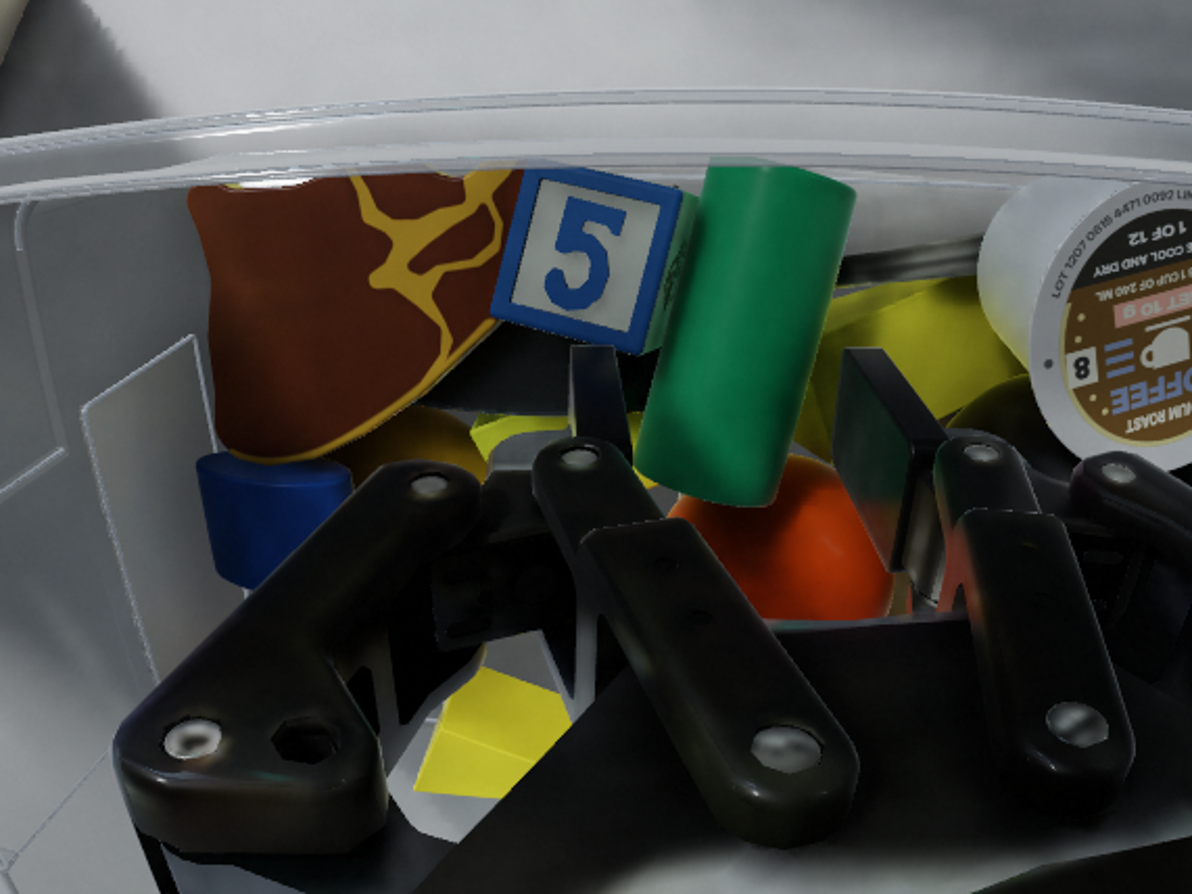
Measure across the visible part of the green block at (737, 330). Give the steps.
Actual size ≈ 2.8 cm
Edges: (670, 313), (818, 351)
Size in pixels = sqrt((818 - 670)^2 + (351 - 313)^2) = 153 px
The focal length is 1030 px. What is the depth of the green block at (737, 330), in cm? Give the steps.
Depth = focal length * actual size / size in pixels = 1030 * 2.8 / 153 = 18.8 cm
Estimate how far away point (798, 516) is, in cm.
19.3
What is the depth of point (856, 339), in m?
0.197
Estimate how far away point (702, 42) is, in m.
0.207
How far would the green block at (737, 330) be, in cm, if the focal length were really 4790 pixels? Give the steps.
Depth = focal length * actual size / size in pixels = 4790 * 2.8 / 153 = 87.7 cm
